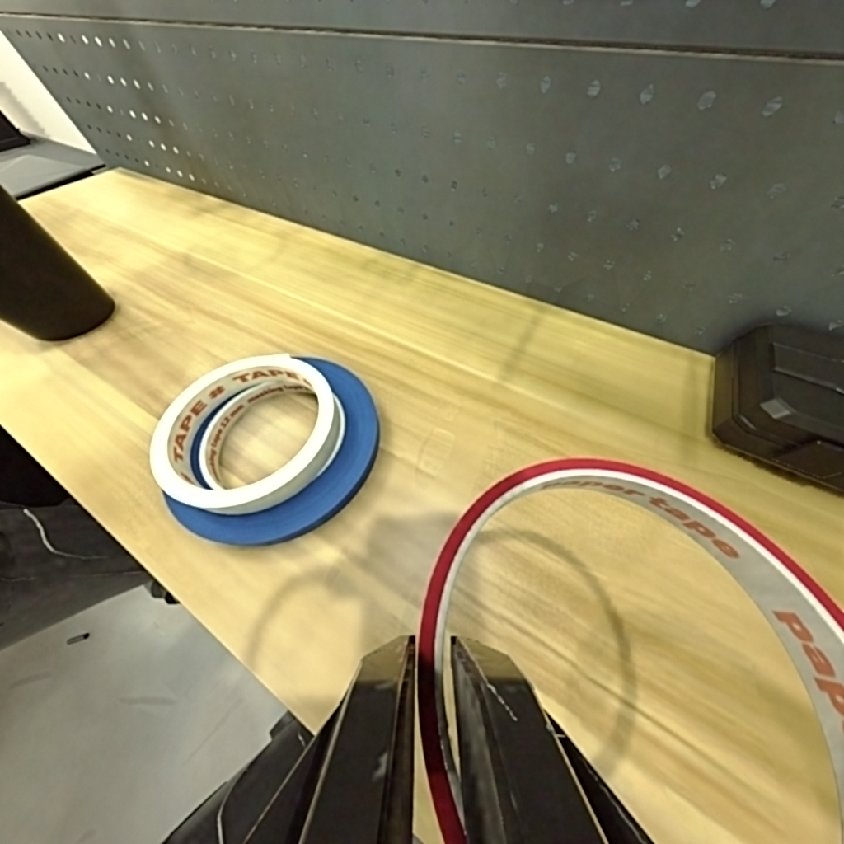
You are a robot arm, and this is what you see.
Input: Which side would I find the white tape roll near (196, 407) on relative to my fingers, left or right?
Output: Left, as far as I can tell.
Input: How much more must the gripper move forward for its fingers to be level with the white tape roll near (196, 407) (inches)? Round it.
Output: 3 inches forward.
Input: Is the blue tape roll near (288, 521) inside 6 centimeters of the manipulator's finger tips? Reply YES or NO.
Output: NO
